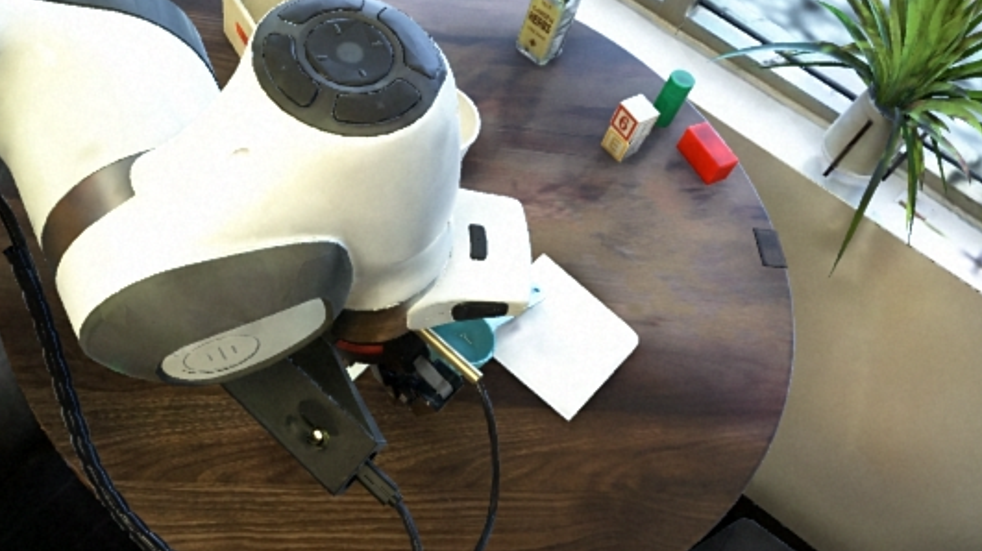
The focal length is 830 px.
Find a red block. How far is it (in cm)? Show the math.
Pixel: (709, 154)
Edges: (688, 129), (726, 178)
Size in pixels = √((726 - 688)² + (178 - 129)²) = 62 px
Real size ≈ 6.7 cm
Distance = focal length · real size / size in pixels = 830 · 6.7 / 62 = 89.7 cm
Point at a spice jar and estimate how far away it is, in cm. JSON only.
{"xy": [557, 21], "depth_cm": 88.7}
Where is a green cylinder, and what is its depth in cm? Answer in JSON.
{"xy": [674, 87], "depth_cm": 88.3}
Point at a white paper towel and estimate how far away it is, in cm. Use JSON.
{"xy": [590, 339], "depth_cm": 76.2}
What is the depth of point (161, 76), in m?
0.332
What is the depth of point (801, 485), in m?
1.681
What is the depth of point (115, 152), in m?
0.309
